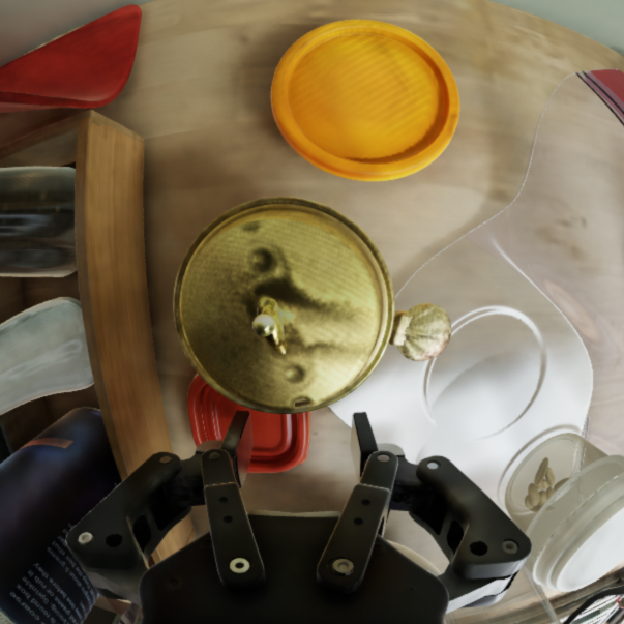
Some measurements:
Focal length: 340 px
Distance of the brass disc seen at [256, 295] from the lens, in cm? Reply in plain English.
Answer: That's 9.5 centimeters.
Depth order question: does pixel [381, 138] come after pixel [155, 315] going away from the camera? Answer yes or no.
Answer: no
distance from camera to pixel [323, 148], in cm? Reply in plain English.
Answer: Roughly 12.8 centimeters.
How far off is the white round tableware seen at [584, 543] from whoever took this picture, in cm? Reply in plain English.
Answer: Close to 10.4 centimeters.
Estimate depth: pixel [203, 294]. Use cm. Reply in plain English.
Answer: 9.8 centimeters or so.
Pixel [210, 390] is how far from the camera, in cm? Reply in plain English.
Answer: Its depth is about 17.6 centimeters.
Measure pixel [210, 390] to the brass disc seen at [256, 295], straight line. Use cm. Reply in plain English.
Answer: I'd say 10.1 centimeters.
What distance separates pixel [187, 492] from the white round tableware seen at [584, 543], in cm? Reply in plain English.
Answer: roughly 19.0 centimeters
